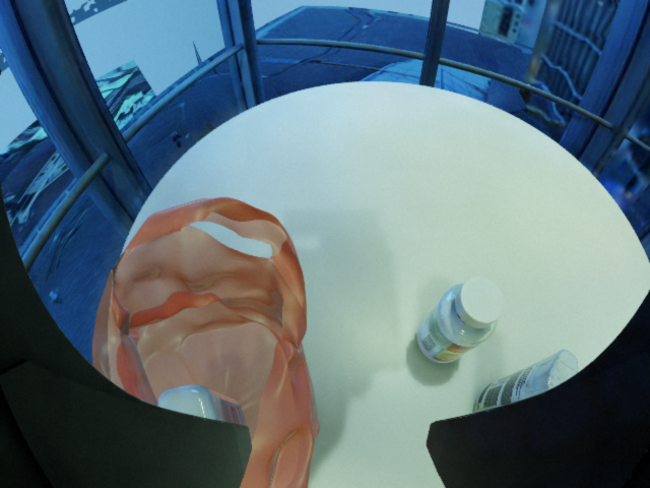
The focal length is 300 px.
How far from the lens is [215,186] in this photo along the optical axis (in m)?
0.41

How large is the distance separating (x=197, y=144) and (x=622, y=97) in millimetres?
1736

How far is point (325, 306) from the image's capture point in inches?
11.97

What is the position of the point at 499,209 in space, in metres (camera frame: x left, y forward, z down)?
(-0.256, 0.385, -0.050)

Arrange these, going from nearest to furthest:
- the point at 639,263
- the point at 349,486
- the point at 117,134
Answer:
the point at 349,486, the point at 639,263, the point at 117,134

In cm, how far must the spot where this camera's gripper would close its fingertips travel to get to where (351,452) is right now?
17.6

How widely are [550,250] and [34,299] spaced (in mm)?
481

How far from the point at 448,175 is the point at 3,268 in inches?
18.73

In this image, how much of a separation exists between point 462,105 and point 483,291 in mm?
534

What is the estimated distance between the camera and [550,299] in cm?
30.1

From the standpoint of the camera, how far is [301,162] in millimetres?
435

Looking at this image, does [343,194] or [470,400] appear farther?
[343,194]

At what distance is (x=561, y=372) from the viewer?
14.4 centimetres

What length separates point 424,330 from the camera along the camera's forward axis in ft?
0.85

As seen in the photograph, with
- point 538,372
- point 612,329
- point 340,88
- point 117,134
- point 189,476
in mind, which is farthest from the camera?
point 117,134

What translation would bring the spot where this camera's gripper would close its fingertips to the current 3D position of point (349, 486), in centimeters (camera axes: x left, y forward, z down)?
(-1.6, 11.2, 14.4)

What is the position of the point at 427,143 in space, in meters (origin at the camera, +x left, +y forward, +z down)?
(-0.174, 0.470, -0.171)

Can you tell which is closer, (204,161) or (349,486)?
(349,486)

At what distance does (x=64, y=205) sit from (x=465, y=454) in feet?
3.14

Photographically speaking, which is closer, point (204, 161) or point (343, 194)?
point (343, 194)

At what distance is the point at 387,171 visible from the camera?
0.42 metres

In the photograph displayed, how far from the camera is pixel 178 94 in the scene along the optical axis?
923mm

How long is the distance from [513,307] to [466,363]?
0.316 ft

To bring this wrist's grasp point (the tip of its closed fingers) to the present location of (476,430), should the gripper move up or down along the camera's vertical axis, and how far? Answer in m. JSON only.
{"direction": "up", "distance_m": 0.021}

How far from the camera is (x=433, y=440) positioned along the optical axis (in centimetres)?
8.3

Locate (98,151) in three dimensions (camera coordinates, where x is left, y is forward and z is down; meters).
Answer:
(0.717, 0.720, -0.290)

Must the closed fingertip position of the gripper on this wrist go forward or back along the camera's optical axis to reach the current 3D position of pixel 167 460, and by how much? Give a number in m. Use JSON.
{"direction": "back", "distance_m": 0.050}
